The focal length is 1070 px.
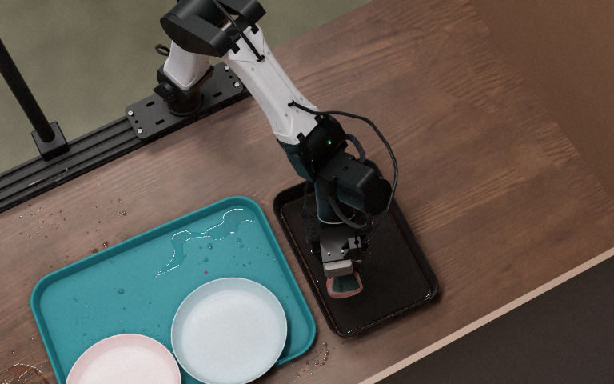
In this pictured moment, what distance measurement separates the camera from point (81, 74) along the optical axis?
2.77 metres

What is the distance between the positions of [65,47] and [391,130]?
125.9 centimetres

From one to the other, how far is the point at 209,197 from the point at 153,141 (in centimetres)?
14.6

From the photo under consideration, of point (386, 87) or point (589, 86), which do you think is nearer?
point (589, 86)

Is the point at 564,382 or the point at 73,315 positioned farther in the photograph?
the point at 73,315

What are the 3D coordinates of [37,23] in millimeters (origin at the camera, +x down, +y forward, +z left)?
(-445, 2836, 711)

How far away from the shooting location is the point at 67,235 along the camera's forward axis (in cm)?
179.7

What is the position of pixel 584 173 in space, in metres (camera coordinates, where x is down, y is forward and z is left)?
(-0.032, 1.805, -0.467)

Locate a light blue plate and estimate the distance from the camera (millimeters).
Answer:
[209, 347], 1692 millimeters

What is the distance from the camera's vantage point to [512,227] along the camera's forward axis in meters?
1.77

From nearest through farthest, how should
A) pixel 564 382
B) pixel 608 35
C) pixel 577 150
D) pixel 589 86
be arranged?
pixel 564 382 → pixel 608 35 → pixel 589 86 → pixel 577 150

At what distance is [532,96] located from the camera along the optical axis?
6.122ft

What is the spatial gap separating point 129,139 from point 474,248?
2.012ft

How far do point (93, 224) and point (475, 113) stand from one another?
0.68 m

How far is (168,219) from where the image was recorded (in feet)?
5.91

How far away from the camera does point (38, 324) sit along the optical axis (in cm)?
171.6

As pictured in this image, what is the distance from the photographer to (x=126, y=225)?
180.0cm

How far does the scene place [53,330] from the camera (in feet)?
5.67
